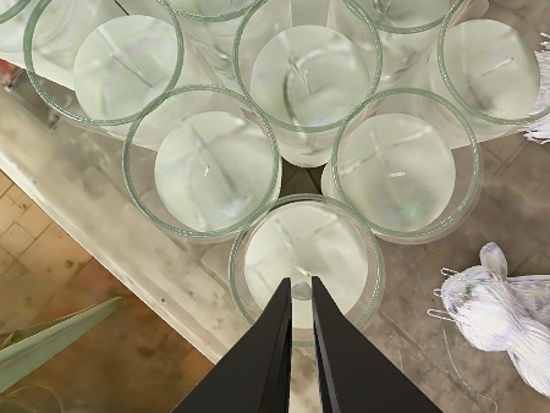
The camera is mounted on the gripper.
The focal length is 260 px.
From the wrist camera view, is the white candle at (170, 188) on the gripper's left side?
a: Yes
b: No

a

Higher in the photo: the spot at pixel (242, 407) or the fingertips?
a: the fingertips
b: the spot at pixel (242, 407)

a

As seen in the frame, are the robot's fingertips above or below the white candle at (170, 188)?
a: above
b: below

b

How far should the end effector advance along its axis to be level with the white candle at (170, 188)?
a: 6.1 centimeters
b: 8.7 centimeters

a

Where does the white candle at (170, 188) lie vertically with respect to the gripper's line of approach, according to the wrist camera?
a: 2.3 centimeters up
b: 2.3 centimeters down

a

